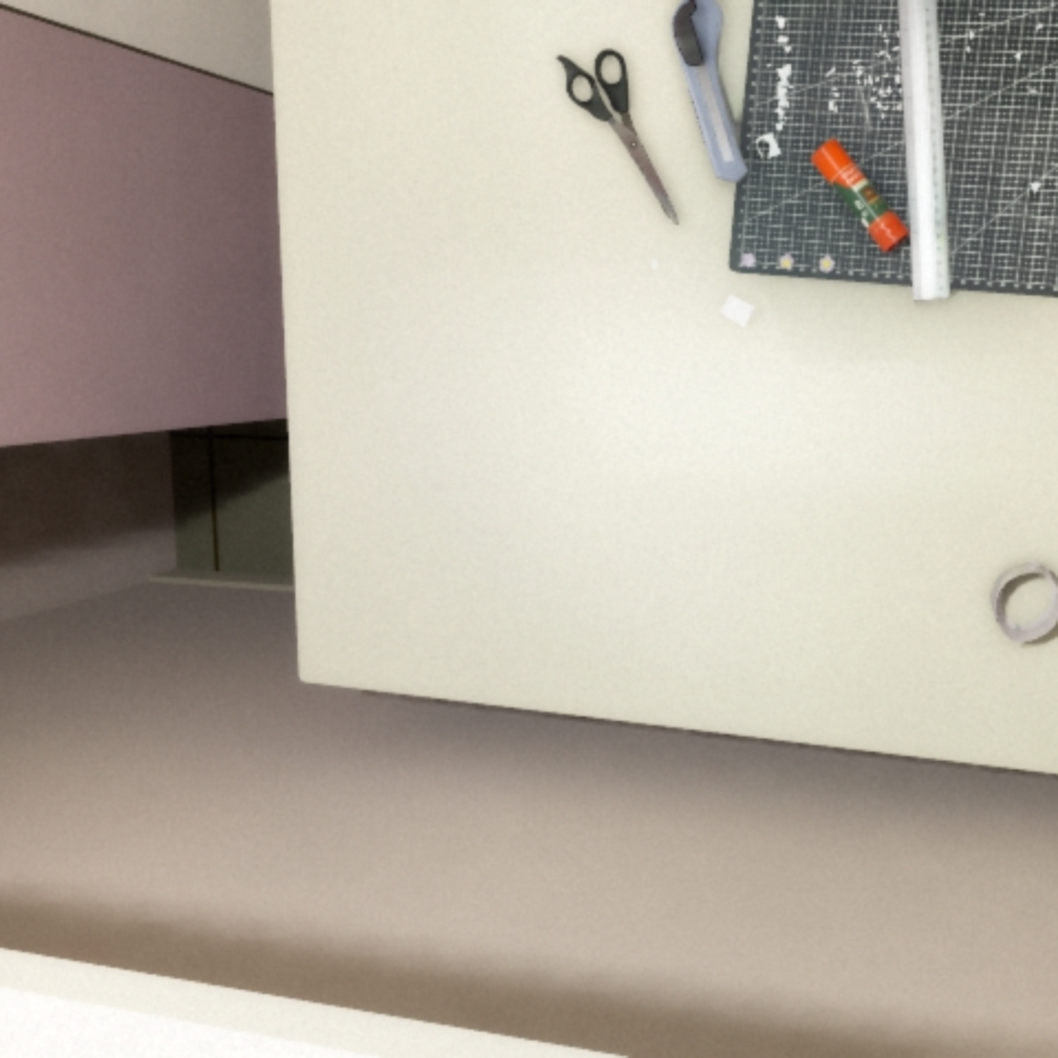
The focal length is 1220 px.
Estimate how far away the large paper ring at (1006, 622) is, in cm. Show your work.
Real size ≈ 5.8 cm
Opposite edges: (1016, 566), (1039, 636)
Apparent size = √((1039 − 1016)² + (636 − 566)²) = 74 px
Depth = focal length × real size ÷ apparent size = 1220 × 5.8 ÷ 74 = 95.6 cm
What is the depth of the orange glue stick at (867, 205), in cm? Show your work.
Real size ≈ 7.3 cm
Opposite edges: (840, 171), (898, 244)
Apparent size = √((898 − 840)² + (244 − 171)²) = 93 px
Depth = focal length × real size ÷ apparent size = 1220 × 7.3 ÷ 93 = 95.8 cm
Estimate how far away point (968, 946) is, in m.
0.821
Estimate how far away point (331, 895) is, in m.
0.888
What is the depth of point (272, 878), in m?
0.917
